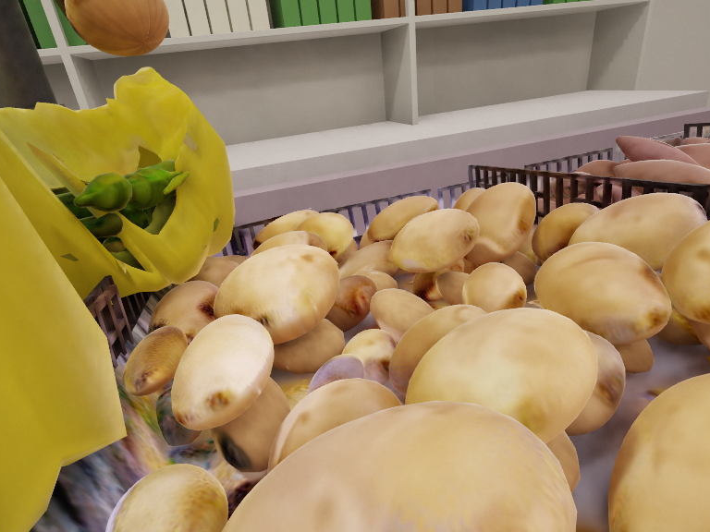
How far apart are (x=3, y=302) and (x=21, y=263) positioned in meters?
0.023

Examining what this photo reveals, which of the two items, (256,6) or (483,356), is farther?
(256,6)

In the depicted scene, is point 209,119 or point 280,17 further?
point 209,119

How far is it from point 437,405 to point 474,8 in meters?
2.186

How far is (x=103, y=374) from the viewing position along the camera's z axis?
19.1 cm

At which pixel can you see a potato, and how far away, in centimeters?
[252, 290], 29.2 centimeters

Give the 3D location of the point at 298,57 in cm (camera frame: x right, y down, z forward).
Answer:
(-28.0, -102.4, 200.2)

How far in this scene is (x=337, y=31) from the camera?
5.840 ft

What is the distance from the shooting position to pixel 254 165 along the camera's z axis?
4.729 ft

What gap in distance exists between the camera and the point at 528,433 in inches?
4.84

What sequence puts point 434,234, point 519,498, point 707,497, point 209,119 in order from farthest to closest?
point 209,119
point 434,234
point 707,497
point 519,498

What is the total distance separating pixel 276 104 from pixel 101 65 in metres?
0.771

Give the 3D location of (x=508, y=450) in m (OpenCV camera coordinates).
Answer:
(0.042, 0.050, 0.111)

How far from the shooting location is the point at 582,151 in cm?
174.0

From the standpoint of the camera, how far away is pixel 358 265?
47.9 cm

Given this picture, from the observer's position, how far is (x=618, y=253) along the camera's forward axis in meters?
0.264

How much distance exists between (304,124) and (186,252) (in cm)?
189.5

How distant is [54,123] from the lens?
1.334 feet
